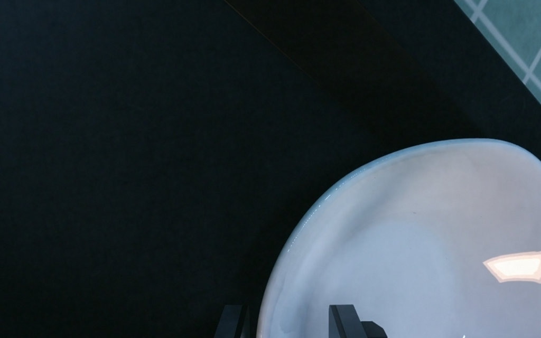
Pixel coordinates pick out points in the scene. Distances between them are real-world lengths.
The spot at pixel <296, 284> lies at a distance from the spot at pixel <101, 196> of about 0.061 metres.
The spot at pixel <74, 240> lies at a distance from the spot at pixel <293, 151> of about 0.071 metres.
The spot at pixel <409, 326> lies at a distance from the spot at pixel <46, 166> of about 0.139 metres.
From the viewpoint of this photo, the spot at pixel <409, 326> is 0.196 metres away.
